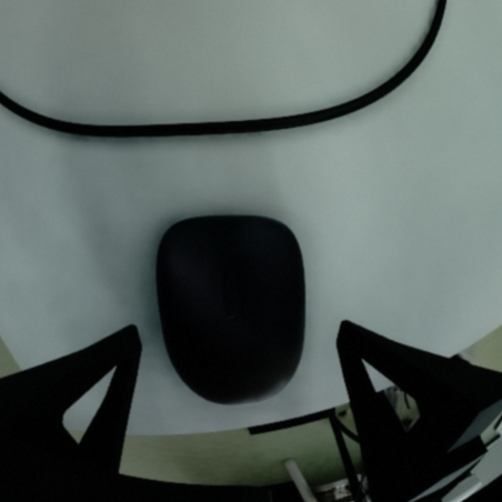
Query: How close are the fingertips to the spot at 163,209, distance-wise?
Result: 67 mm
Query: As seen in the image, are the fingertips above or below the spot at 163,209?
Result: below
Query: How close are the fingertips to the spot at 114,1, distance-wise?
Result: 176 mm
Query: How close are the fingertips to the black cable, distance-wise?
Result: 164 mm
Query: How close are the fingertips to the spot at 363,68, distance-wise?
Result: 139 mm
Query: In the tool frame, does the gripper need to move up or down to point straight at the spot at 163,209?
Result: up
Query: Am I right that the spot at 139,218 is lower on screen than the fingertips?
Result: no
